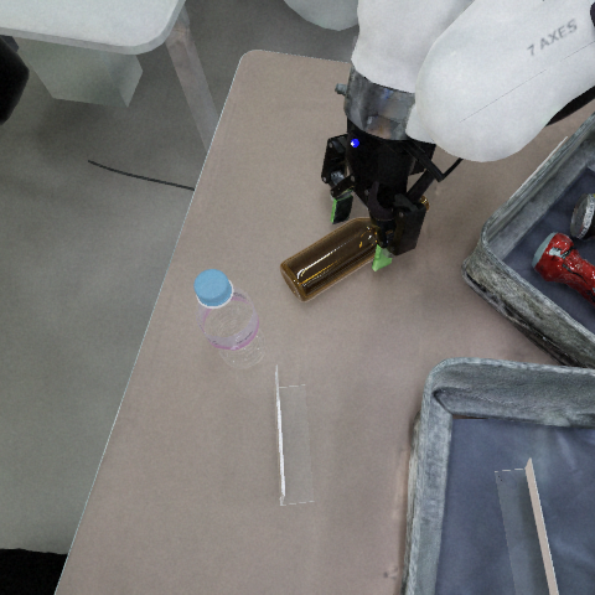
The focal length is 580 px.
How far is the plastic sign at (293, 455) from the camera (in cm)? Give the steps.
Real size ~ 12.1 cm
Edge pixels: (290, 385), (296, 503)
Size in pixels = sqrt((296 - 290)**2 + (503 - 385)**2) = 118 px
Depth = focal length * real size / size in pixels = 580 * 12.1 / 118 = 59.5 cm
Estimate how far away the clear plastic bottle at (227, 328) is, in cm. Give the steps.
Real size ~ 5.3 cm
Edge pixels: (207, 339), (257, 313)
Size in pixels = sqrt((257 - 207)**2 + (339 - 313)**2) = 56 px
Depth = focal length * real size / size in pixels = 580 * 5.3 / 56 = 54.9 cm
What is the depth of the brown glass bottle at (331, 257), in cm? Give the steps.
Real size ~ 5.3 cm
Edge pixels: (320, 238), (344, 278)
Size in pixels = sqrt((344 - 320)**2 + (278 - 238)**2) = 47 px
Depth = focal length * real size / size in pixels = 580 * 5.3 / 47 = 65.4 cm
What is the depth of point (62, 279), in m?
1.623
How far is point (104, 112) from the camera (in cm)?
187.2
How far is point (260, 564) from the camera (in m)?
0.559
